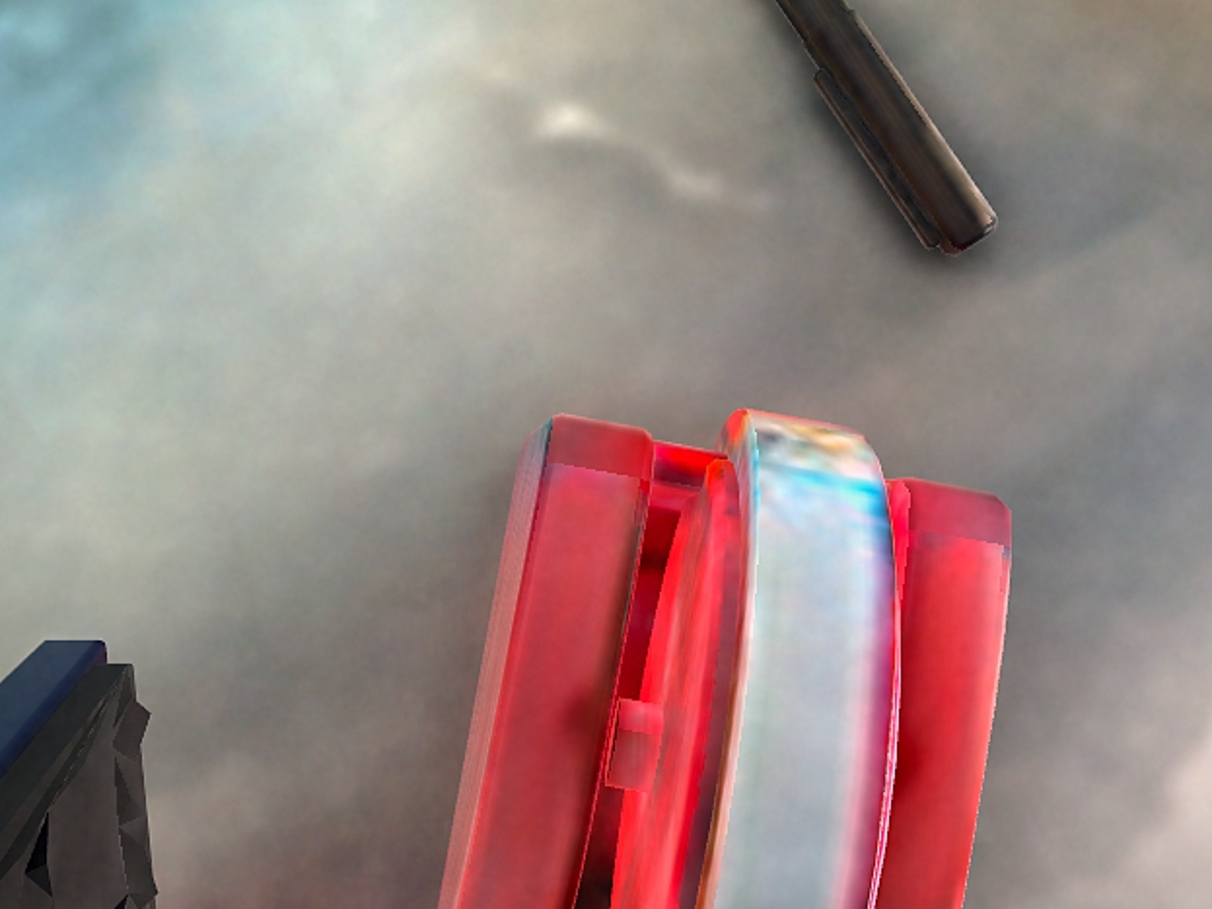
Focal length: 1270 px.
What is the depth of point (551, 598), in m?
0.132
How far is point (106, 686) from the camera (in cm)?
7.1
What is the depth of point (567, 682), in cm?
13.1
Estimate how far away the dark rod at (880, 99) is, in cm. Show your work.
True span ≈ 1.2 cm
Edges: (842, 126), (904, 83)
Span in the image = sqrt((904 - 842)^2 + (126 - 83)^2) = 75 px
Depth = focal length * true span / span in the image = 1270 * 1.2 / 75 = 20.3 cm
